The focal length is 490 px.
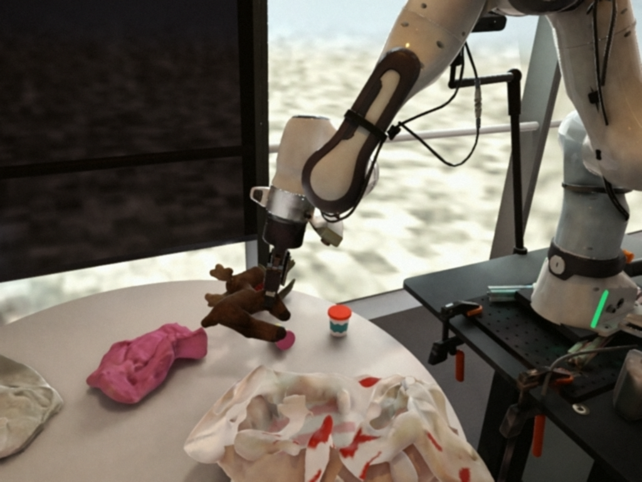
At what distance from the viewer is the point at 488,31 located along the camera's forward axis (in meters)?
0.946

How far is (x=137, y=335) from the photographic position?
3.449 feet

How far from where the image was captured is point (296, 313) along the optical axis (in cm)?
114.8

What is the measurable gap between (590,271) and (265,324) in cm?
59.1

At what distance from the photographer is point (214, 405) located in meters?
0.735

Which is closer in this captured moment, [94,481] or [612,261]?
[94,481]

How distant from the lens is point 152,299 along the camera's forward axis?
1181 mm

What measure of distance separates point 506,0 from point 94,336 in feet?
3.216

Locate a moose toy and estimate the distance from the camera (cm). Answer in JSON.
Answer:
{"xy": [239, 299], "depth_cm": 89.9}

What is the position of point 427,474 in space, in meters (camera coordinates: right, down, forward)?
(0.151, 0.329, 0.698)

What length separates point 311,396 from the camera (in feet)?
2.916

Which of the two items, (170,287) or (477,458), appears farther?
(170,287)

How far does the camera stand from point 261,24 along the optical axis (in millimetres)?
1684

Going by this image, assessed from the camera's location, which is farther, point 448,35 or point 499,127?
point 499,127

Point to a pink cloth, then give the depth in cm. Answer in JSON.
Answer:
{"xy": [123, 361], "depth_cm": 90.2}

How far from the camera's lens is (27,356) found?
978 mm

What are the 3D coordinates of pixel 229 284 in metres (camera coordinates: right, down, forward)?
(-0.179, 0.085, 0.966)

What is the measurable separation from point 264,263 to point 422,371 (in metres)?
1.194

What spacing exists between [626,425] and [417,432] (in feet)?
1.183
